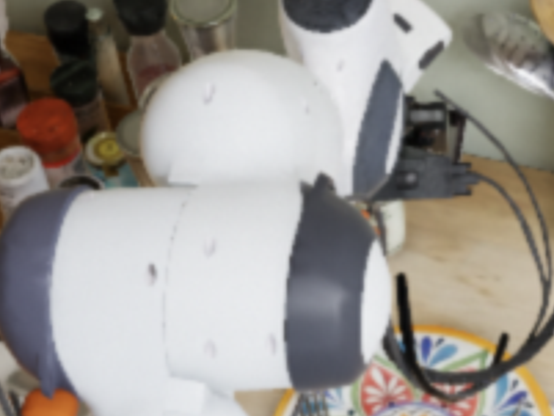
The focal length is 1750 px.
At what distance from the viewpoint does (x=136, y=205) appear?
3.152 ft

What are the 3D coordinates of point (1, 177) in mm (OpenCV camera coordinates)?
(-262, -29, 1734)

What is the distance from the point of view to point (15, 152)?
1757 mm

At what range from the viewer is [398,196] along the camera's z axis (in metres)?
1.443

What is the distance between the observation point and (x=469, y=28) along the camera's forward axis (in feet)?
5.356

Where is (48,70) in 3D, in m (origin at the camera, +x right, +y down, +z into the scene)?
(-0.248, -0.151, 1.974)

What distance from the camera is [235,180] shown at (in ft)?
3.232

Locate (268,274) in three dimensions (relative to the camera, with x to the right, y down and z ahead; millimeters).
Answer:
(-4, 35, 927)

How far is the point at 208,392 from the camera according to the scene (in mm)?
960

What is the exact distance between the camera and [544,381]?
5.440 ft

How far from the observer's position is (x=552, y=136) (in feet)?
5.842

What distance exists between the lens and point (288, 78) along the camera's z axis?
1.038 meters
